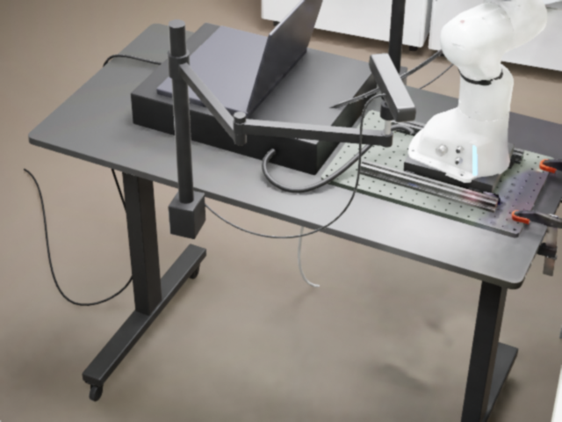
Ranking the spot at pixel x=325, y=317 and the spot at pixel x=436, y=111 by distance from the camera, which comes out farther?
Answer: the spot at pixel x=325, y=317
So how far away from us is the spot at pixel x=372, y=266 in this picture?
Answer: 3.73 meters
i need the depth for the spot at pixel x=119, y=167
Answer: 2.70 meters
